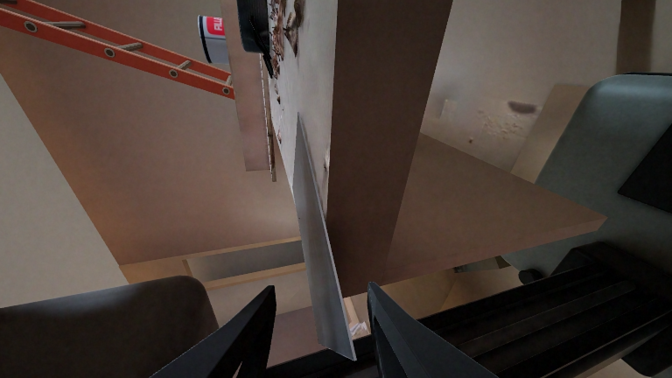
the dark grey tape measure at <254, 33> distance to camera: 11.9 in
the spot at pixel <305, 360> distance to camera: 8.7 in
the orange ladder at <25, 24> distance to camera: 34.8 in
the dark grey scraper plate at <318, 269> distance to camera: 5.0 in
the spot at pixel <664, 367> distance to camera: 12.4 in
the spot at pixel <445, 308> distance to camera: 43.8 in
